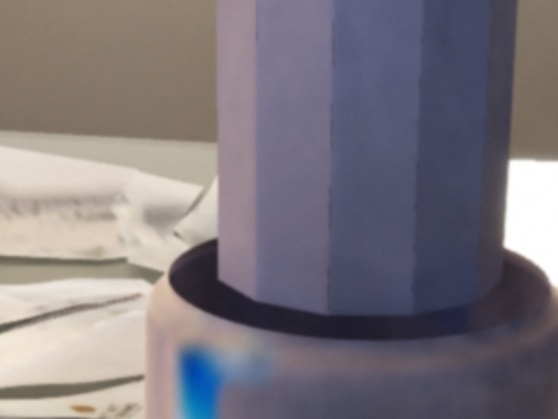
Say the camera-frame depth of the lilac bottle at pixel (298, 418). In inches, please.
6.0
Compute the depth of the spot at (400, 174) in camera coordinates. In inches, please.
6.1
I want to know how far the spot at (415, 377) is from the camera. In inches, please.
5.9
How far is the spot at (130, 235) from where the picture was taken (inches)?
32.3
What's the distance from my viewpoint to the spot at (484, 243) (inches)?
6.5
